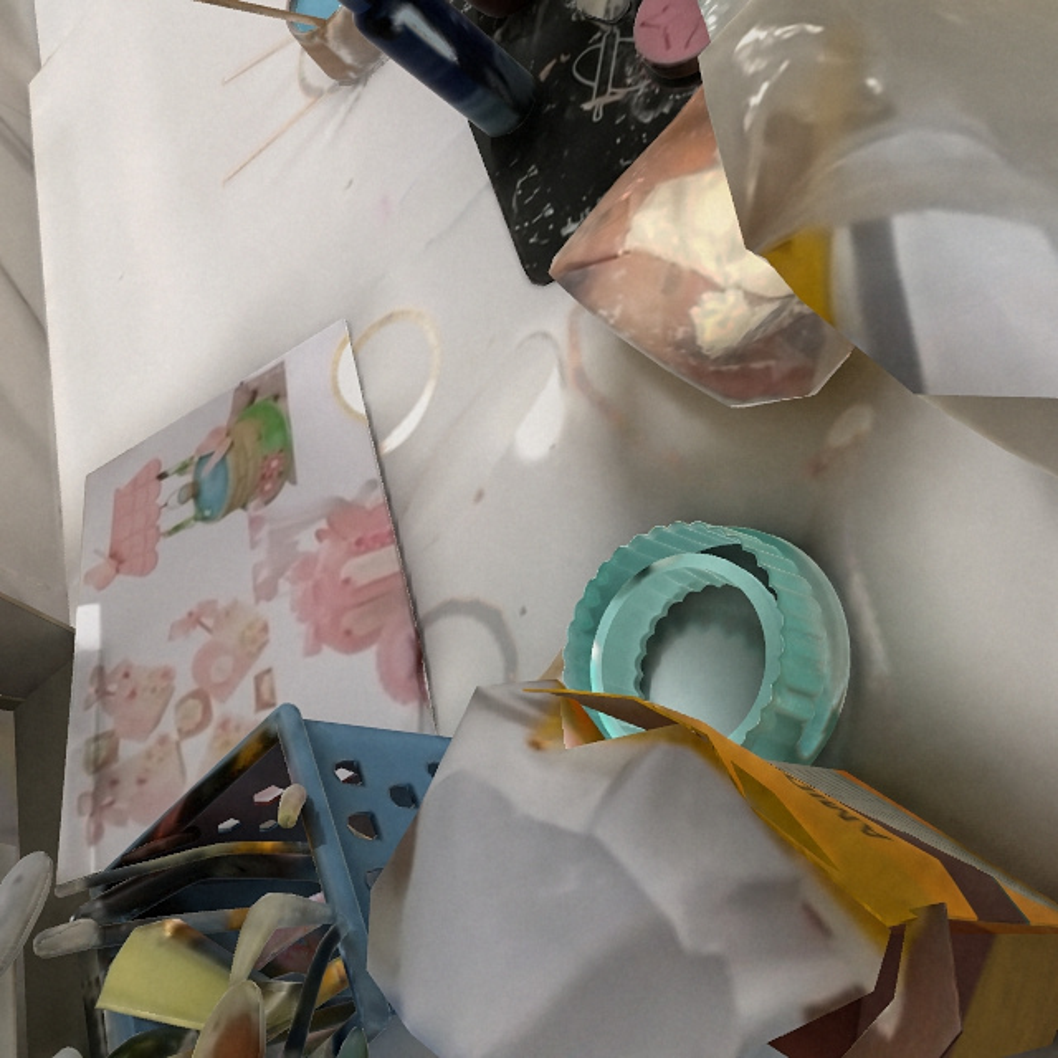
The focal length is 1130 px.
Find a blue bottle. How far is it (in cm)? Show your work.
Pixel: (503, 88)
Edge pixels: (424, 85), (473, 23)
Size in pixels = √((473 - 424)² + (85 - 23)²) = 79 px
Physical size ≈ 3.1 cm
Depth = focal length × physical size / size in pixels = 1130 × 3.1 / 79 = 44.3 cm
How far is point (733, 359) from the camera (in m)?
0.36
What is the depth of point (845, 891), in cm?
18.2
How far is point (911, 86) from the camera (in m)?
0.18
